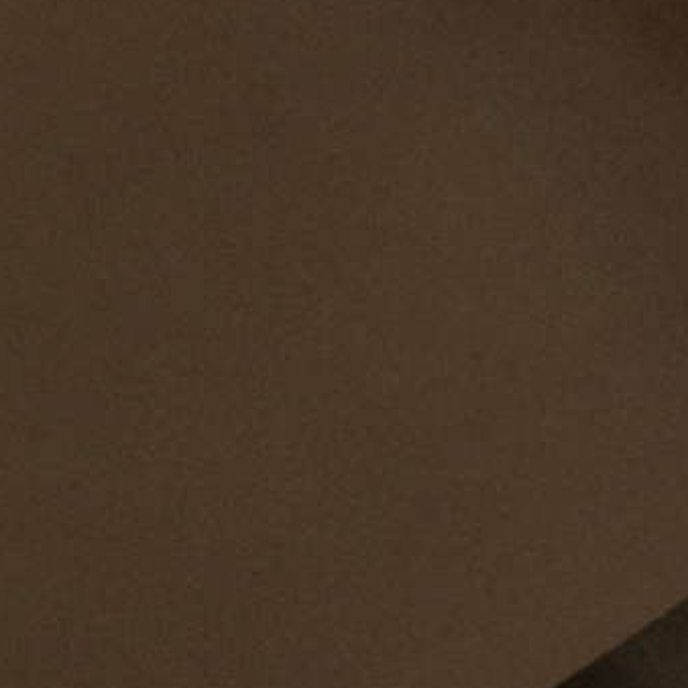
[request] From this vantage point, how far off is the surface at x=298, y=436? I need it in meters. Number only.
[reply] 0.121
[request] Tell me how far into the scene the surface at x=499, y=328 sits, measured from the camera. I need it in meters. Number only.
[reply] 0.126
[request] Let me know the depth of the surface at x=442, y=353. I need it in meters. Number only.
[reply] 0.125
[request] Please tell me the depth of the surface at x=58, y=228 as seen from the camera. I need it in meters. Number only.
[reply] 0.125
